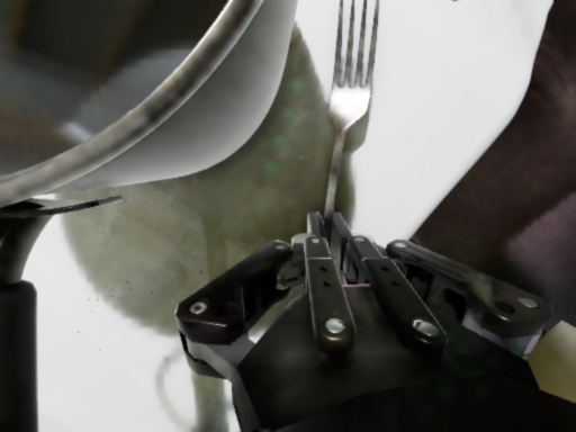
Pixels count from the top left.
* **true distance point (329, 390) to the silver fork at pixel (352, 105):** 14.5 cm.
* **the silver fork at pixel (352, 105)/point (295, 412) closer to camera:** Point (295, 412).
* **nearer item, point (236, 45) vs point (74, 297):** Point (236, 45).
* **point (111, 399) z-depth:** 20.3 cm.
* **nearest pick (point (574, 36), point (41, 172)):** Point (41, 172).
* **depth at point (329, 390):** 6.1 cm.
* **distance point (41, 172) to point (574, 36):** 168.3 cm.
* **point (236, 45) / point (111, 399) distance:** 27.3 cm.
